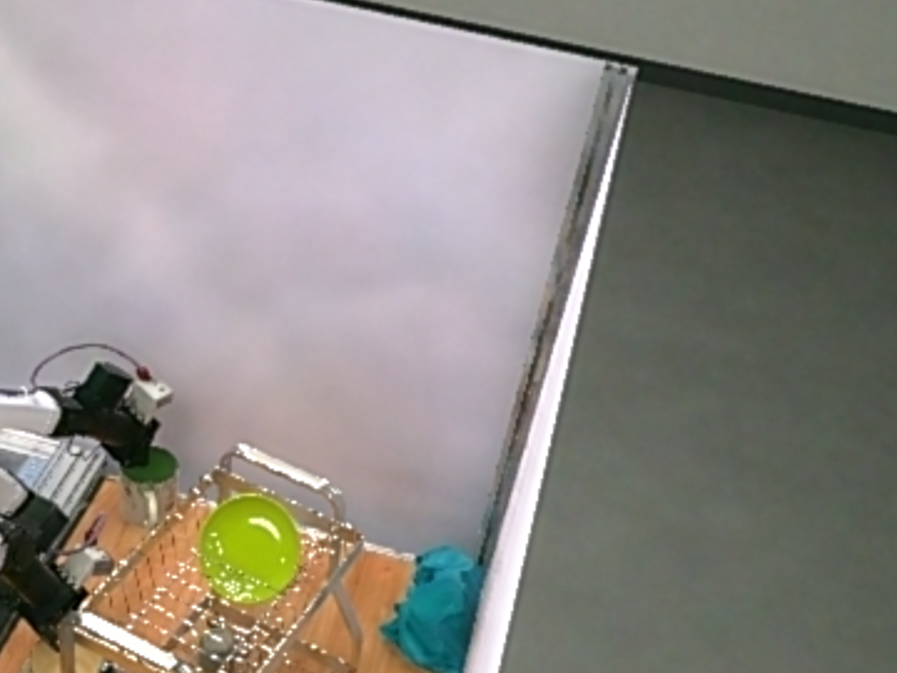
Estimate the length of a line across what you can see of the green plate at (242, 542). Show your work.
True size ≈ 14.7 cm
Edge pixels: (199, 548), (300, 548)
Size in the image = 300 − 199 = 101 px
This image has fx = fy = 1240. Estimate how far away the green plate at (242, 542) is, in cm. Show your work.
Distance = focal length × true size / size in the image = 1240 × 14.7 / 101 = 180.5 cm
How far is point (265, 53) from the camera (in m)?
1.746
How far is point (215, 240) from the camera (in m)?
1.977
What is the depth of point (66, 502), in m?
2.250
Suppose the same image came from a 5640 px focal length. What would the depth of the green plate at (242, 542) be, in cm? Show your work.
Distance = focal length × true size / size in the image = 5640 × 14.7 / 101 = 820.9 cm
